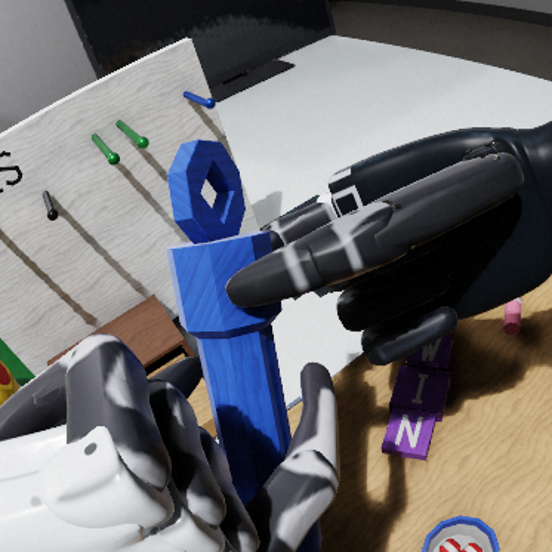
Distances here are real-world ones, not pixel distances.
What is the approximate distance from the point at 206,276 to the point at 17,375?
0.38 m

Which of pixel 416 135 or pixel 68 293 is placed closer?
pixel 68 293

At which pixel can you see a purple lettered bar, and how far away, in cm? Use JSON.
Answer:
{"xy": [415, 426], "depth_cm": 34.3}

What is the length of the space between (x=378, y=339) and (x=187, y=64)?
0.980ft

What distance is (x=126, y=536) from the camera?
78 mm

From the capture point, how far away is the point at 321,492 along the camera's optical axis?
0.13 meters

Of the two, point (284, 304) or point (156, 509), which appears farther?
point (284, 304)

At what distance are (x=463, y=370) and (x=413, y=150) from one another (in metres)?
0.26

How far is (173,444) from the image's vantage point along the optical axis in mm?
102

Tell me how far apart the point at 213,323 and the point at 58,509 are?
0.09m

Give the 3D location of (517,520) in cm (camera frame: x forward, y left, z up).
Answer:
(28.0, -16.4, -17.3)

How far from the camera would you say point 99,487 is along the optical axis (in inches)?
2.96

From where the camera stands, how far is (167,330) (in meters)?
0.44

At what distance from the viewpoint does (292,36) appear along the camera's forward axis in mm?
1001

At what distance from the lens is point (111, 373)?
0.10 metres

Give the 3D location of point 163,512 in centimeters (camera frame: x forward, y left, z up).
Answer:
(8.1, 2.0, -4.4)

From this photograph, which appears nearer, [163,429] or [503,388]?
[163,429]

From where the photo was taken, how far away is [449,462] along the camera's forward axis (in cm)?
32.9
